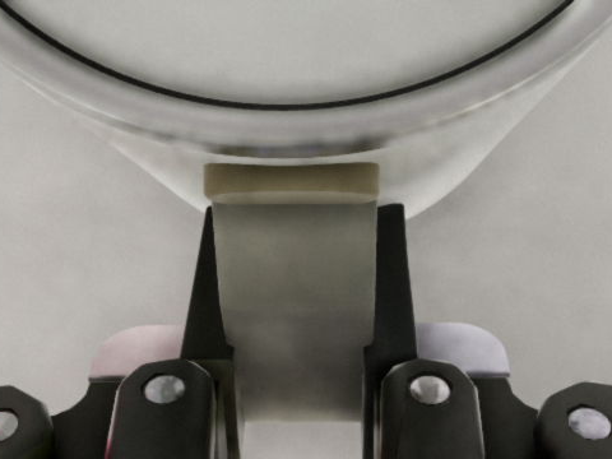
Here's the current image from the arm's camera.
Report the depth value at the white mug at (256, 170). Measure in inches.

3.6 in

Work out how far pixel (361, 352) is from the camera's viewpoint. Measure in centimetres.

11.9 cm

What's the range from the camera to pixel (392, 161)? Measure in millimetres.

97 mm

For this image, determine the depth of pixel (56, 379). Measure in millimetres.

192 mm

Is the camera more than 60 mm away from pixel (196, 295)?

Yes

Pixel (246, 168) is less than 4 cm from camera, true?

No

